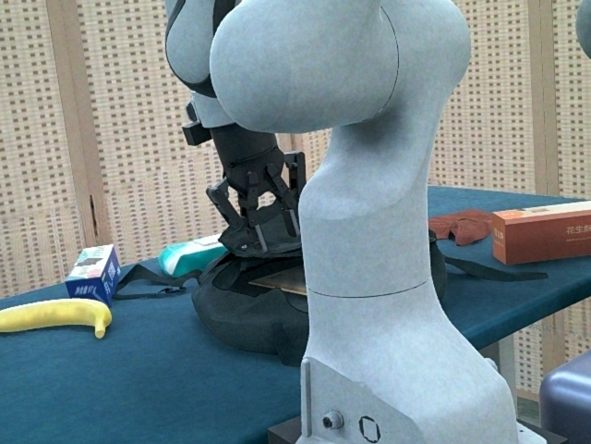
For the log: distance between the yellow banana seen at [38, 319] and the biscuit box seen at [527, 242]? A rough figure will do.
=> approx. 0.7 m
Depth estimate for the yellow banana seen at [38, 319], please. A rough figure will do.
=> approx. 1.2 m
The snack box seen at [103, 278] to the spot at [138, 86], how far? A rough figure will do.
=> approx. 0.8 m
How far apart are the spot at [103, 86] and the spot at [555, 192] in real space, point to point? A rough figure will do.
=> approx. 1.1 m
Going by depth from the camera, is the biscuit box seen at [527, 242] the nearer one relative to the spot at [555, 192]? Yes or no?
=> yes
Please give distance of the spot at [107, 175] from the spot at [579, 230]. A rough figure will do.
=> approx. 1.1 m
